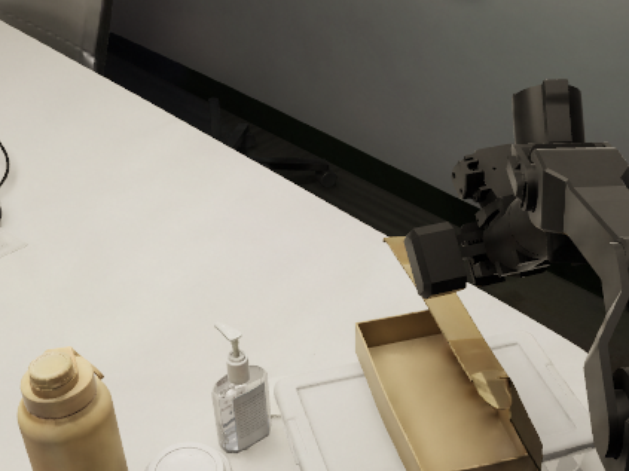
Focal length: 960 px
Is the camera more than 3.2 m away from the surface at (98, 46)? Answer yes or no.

no

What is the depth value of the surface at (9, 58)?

about 2.26 m

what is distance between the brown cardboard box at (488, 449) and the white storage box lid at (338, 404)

about 0.18 m

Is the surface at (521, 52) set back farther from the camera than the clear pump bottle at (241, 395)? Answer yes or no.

yes

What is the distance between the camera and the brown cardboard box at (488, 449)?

about 1.02 m

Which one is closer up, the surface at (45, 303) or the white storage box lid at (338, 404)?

the white storage box lid at (338, 404)

